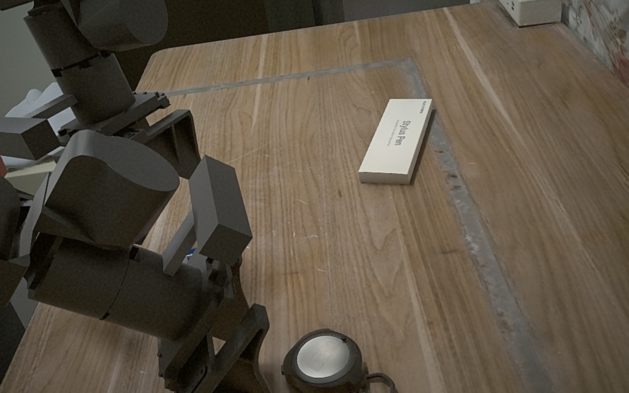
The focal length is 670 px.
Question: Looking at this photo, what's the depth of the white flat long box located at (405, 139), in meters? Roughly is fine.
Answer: 0.86 metres

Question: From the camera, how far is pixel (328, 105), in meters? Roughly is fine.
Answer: 1.00 metres

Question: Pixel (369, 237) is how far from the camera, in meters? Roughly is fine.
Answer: 0.73 metres

